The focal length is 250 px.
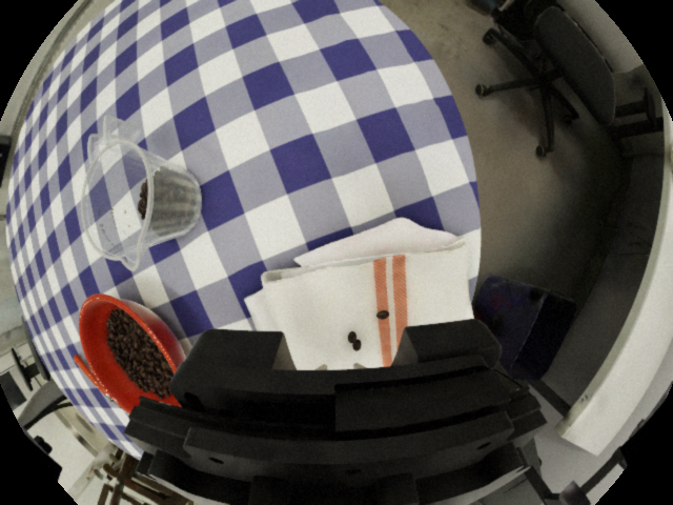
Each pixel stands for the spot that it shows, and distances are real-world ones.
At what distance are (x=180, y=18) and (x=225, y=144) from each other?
0.22 m

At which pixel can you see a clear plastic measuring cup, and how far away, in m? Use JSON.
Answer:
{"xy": [124, 233], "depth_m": 0.156}

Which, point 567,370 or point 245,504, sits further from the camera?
point 567,370

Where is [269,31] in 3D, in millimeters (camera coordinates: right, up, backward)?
(-68, 225, -176)

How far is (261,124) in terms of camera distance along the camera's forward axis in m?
0.19

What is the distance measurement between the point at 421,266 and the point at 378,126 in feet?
0.41

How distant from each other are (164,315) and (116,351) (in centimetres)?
10.3

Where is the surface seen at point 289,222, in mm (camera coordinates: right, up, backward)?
(-39, 25, -206)

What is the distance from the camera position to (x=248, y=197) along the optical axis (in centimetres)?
20.2

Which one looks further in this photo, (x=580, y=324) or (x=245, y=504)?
(x=580, y=324)

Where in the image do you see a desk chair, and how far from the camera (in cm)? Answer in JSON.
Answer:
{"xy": [533, 82], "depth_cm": 68.4}

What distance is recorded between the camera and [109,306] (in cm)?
18.9

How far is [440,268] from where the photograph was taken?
0.18m

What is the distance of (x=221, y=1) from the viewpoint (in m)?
0.16

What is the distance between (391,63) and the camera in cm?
18.5

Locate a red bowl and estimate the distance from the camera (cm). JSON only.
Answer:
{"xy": [126, 398], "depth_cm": 18.8}

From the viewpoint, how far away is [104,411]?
24.7 cm

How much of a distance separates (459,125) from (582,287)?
159.6 cm

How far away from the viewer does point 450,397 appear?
0.105ft
